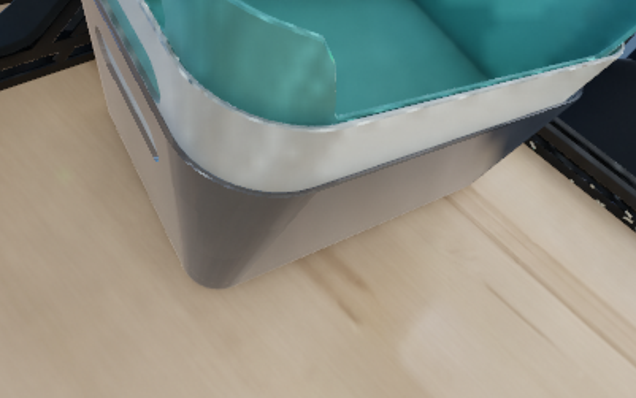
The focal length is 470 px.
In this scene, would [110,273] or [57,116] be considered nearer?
[110,273]

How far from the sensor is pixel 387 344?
0.673 feet

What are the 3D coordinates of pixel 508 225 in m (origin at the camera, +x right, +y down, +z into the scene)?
(0.108, 0.015, 0.266)

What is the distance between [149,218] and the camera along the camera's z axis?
0.681 ft

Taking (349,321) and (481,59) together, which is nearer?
(349,321)

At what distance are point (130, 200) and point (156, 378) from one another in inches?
3.04

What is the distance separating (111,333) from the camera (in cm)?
17.7

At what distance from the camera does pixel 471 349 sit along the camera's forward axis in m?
0.21

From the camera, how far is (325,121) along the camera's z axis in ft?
0.37

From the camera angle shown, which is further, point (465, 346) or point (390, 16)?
point (390, 16)

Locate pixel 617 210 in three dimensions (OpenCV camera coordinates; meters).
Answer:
(0.190, 0.007, 0.295)

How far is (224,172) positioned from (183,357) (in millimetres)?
89

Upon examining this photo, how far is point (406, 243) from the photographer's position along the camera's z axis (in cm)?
23.9

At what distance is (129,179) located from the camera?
21.5 cm

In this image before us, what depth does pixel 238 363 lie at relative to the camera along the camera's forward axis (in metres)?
0.18

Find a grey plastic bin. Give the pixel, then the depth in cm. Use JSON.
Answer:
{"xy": [230, 218], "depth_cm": 14.0}

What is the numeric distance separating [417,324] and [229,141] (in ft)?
0.46
